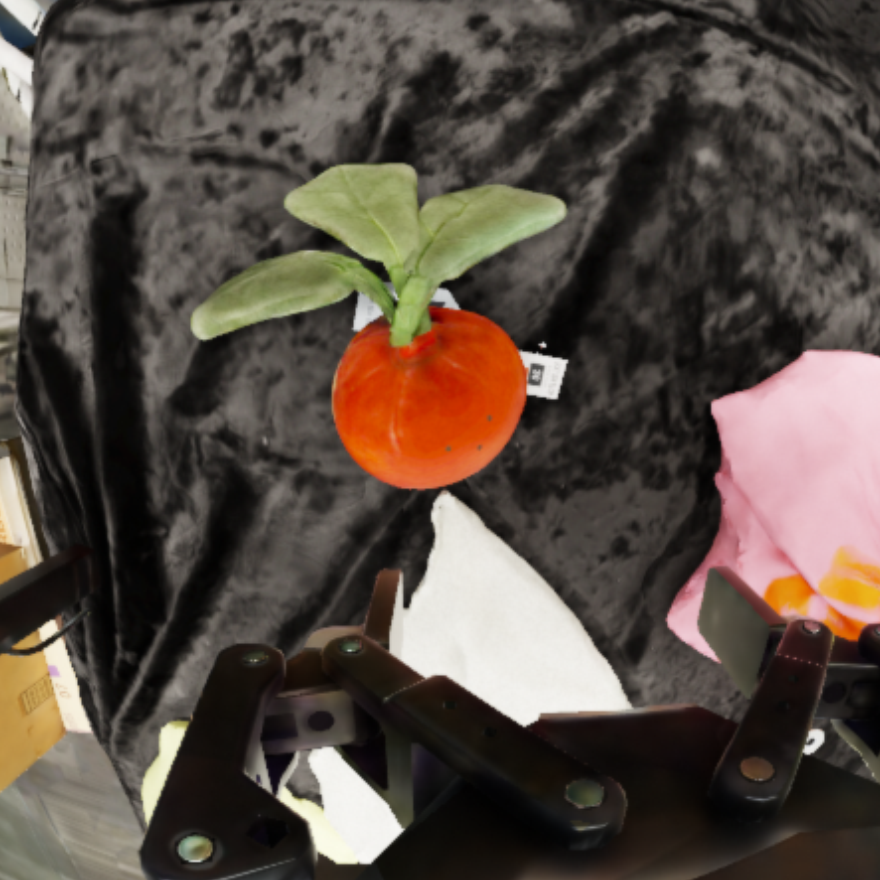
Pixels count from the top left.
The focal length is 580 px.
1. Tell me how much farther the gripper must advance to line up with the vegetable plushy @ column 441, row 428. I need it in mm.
It's 56 millimeters.
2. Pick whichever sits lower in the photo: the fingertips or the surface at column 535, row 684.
The surface at column 535, row 684 is lower in the photo.
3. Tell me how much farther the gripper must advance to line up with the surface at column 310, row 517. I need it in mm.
It's 121 millimeters.
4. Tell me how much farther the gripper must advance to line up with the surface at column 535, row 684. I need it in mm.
It's 84 millimeters.
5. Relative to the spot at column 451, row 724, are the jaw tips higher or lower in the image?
In the image, the jaw tips appear higher than the spot at column 451, row 724.
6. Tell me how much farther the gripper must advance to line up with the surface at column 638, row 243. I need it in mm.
It's 123 millimeters.
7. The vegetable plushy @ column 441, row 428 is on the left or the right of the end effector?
Going by the photo, left.
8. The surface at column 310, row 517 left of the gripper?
yes
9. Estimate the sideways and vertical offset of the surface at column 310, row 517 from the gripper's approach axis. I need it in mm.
The gripper should go 104 millimeters left and 24 millimeters down.
